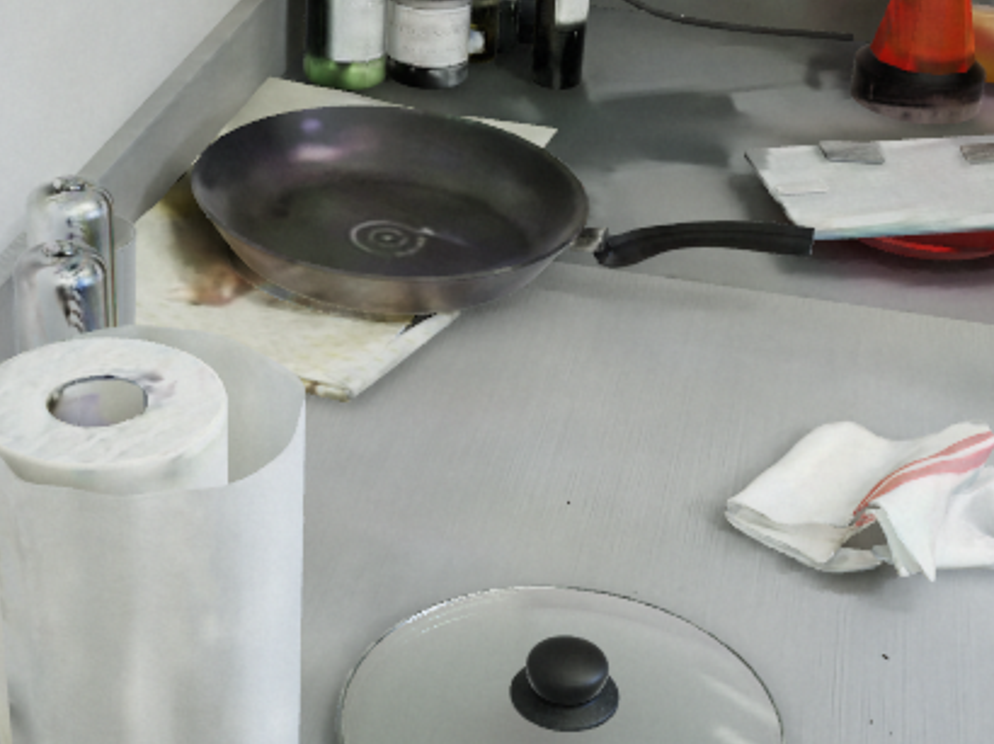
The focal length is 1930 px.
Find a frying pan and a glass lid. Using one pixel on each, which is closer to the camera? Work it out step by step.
Frying pan: at (347, 202), depth ≈ 161.7 cm
Glass lid: at (672, 720), depth ≈ 105.1 cm
Comparison: 105.1 < 161.7
Closer to the camera: glass lid
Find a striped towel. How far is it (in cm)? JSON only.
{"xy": [939, 512], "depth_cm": 122.7}
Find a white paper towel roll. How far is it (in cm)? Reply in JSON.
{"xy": [129, 432], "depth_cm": 79.1}
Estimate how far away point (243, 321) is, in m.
1.413
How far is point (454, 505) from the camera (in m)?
1.261
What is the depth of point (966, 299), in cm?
158.2
